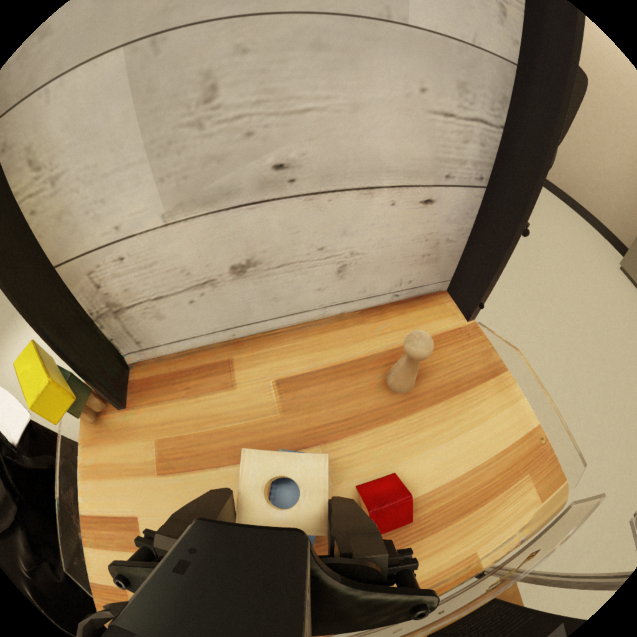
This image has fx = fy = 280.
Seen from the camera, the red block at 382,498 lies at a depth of fourteen centimetres.
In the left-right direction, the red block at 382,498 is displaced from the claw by six centimetres right.
